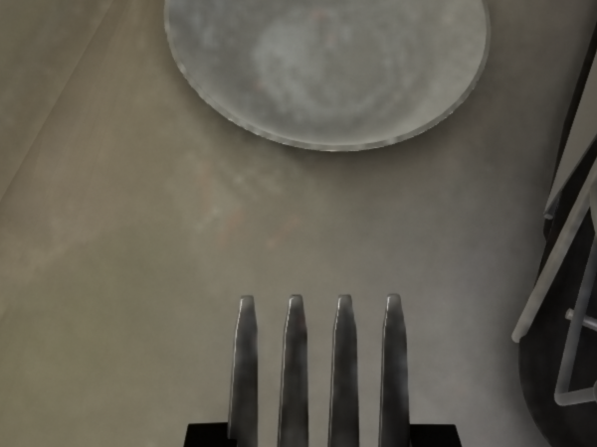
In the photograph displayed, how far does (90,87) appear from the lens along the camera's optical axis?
0.329 m

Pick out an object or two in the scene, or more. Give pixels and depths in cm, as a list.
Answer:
- silver fork [342,402]: 9.6 cm

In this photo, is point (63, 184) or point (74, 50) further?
point (74, 50)

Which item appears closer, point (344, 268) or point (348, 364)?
point (348, 364)

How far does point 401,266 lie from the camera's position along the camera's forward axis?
0.302 m

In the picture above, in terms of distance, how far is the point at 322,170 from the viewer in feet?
1.047

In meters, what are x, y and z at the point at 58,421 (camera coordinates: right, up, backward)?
(-0.087, -0.072, -0.264)

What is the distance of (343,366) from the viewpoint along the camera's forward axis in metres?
0.094

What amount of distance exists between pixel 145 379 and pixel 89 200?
8.1 centimetres

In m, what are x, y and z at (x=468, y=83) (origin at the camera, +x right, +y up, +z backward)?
(0.068, 0.056, -0.302)

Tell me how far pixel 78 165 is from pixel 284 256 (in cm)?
9.6

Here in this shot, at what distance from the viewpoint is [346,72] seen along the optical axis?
0.337 metres

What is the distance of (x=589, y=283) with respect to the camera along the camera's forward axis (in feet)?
0.810

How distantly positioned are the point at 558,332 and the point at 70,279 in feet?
0.603

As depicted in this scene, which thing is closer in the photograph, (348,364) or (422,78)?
(348,364)

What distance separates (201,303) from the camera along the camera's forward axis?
0.288 meters

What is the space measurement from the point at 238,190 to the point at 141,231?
0.144 ft

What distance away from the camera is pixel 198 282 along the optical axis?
0.292 meters
